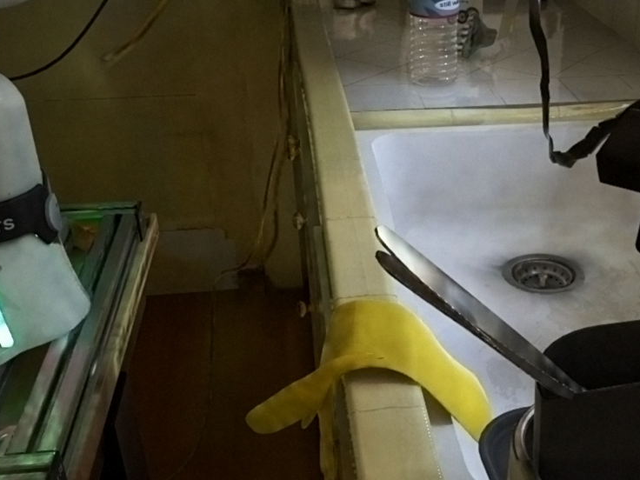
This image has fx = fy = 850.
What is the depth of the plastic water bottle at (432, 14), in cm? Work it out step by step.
Real size ~ 6.9 cm
Edge pixels: (409, 14), (458, 14)
Size in pixels = 458 - 409 = 49 px
Distance from the camera = focal length * real size / size in pixels = 850 * 6.9 / 49 = 119.7 cm
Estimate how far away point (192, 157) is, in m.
2.307
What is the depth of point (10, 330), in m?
0.766
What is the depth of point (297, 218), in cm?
152.0
